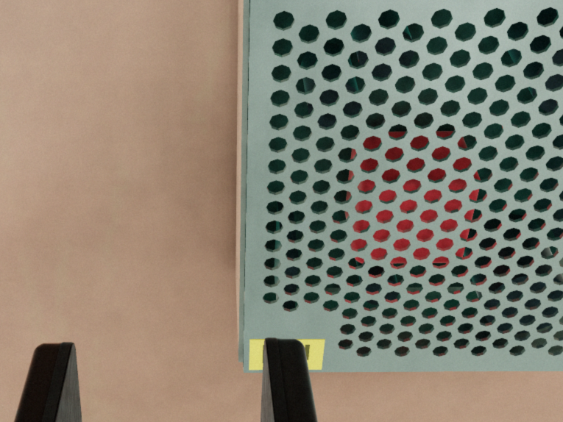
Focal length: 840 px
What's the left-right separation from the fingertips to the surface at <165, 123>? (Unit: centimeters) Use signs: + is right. -0.4
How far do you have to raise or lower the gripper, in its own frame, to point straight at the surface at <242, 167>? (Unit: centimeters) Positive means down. -1.3
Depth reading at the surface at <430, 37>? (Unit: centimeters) 16.3
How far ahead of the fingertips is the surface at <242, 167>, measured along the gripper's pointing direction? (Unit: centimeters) 5.9
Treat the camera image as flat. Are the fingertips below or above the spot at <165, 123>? below
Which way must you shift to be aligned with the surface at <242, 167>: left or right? right
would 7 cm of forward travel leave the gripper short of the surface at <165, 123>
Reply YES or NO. YES
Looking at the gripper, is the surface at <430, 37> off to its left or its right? right
